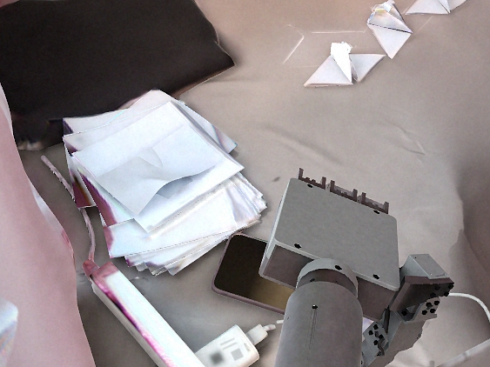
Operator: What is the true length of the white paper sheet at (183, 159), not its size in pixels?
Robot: 0.136 metres
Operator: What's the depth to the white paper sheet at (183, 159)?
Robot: 0.783 metres
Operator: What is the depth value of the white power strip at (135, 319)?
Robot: 0.647 metres
